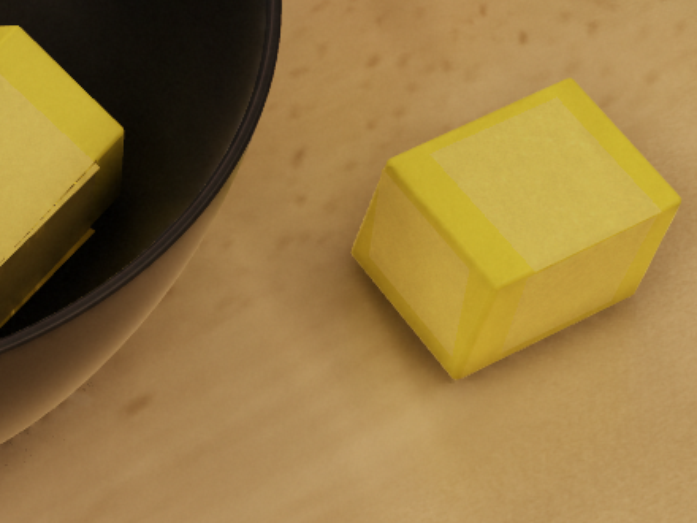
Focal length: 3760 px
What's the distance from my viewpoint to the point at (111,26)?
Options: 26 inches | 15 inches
26 inches
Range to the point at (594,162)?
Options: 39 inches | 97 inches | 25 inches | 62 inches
25 inches
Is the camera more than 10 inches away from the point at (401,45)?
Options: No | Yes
Yes
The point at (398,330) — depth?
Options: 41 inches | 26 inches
26 inches
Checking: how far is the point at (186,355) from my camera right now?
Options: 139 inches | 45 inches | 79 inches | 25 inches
25 inches
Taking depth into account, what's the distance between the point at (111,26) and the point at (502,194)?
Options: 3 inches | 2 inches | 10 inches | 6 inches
3 inches
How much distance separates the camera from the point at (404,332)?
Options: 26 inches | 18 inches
26 inches
